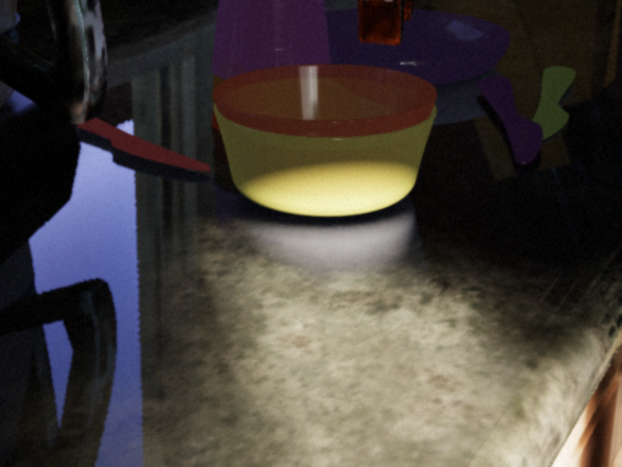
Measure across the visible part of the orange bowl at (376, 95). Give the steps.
Physical span ≈ 11.9 cm
Edge pixels: (214, 100), (435, 100)
Span in pixels = 435 - 214 = 221 px
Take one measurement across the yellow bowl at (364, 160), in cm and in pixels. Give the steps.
Physical span ≈ 10.1 cm
Edge pixels: (227, 159), (420, 160)
Span in pixels = sqrt((420 - 227)^2 + (160 - 159)^2) = 193 px
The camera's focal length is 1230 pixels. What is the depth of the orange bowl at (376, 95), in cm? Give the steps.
Distance from the camera = focal length * physical span / span in pixels = 1230 * 11.9 / 221 = 66.2 cm
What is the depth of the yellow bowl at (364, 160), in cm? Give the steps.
Distance from the camera = focal length * physical span / span in pixels = 1230 * 10.1 / 193 = 64.4 cm
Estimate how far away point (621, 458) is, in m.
0.750
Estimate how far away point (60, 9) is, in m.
0.620
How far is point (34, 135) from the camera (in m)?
0.697
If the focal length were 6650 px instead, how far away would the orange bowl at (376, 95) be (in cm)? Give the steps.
Distance from the camera = focal length * physical span / span in pixels = 6650 * 11.9 / 221 = 358.1 cm
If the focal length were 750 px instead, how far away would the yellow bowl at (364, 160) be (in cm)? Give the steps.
Distance from the camera = focal length * physical span / span in pixels = 750 * 10.1 / 193 = 39.2 cm
